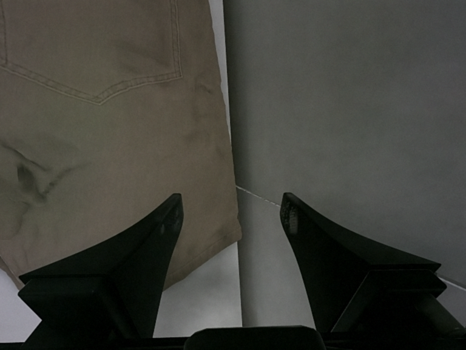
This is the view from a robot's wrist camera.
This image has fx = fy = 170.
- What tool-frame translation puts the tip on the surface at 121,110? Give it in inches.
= 3.9 to the left, 2.2 up, 2.7 forward
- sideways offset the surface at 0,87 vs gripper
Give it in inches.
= 6.9 to the left
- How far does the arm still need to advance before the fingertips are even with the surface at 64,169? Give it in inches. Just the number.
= 1.7
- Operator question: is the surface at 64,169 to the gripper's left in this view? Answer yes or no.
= Yes.
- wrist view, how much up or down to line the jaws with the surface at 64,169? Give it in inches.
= 0.3 up
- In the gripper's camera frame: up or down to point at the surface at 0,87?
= up
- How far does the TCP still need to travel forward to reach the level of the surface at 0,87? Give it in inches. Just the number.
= 2.1
